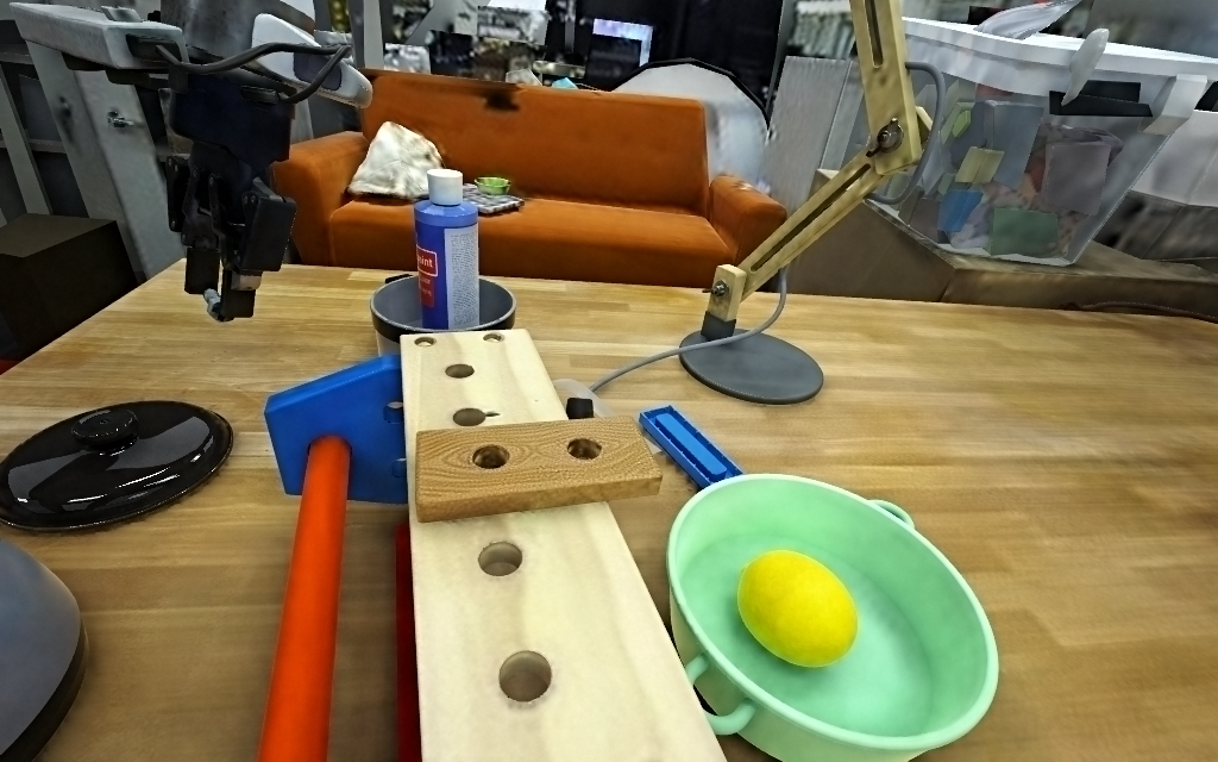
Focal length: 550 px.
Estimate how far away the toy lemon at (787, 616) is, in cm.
28.1
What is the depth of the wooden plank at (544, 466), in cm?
20.3
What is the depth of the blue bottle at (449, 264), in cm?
44.9
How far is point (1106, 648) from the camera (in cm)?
32.2
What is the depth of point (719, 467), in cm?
40.3
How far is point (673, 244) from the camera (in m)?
2.17
